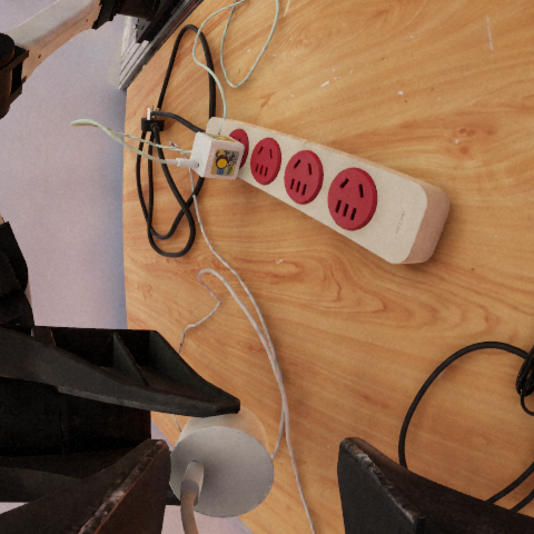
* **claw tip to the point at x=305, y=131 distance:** 249 millimeters
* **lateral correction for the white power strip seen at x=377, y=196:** right
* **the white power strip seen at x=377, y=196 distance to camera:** 186 millimeters
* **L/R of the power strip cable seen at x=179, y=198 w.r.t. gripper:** left
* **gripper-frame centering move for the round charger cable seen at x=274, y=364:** right by 20 millimeters, then up by 13 millimeters
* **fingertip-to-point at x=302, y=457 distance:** 230 millimeters
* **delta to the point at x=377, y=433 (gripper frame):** right by 92 millimeters, then down by 36 millimeters, then forward by 133 millimeters
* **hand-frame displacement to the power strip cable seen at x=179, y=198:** left by 83 millimeters, then up by 188 millimeters, then forward by 308 millimeters
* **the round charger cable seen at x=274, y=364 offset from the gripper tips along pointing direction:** 171 millimeters
